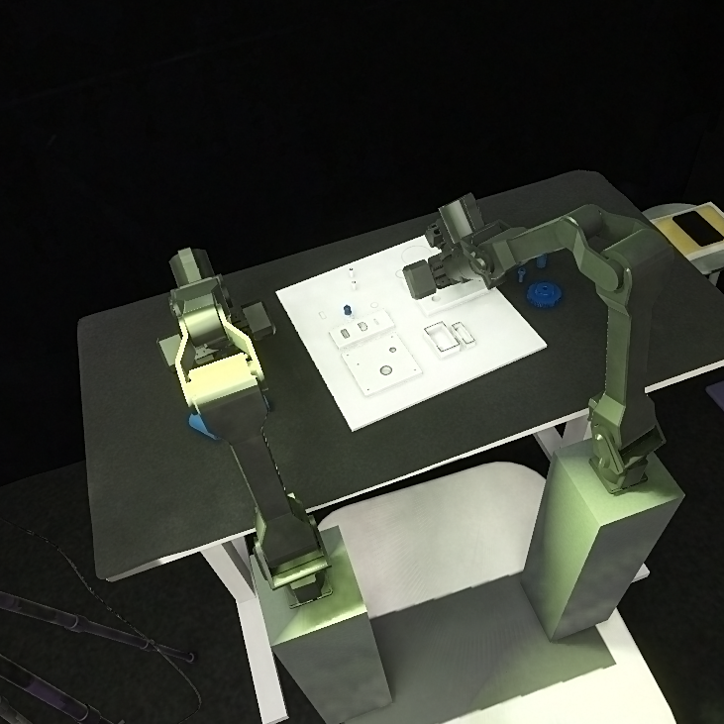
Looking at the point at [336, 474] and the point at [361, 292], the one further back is the point at [361, 292].
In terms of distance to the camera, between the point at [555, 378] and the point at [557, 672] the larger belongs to the point at [557, 672].
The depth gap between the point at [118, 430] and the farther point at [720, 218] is 0.69 meters.
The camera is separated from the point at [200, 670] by 1.66 meters.
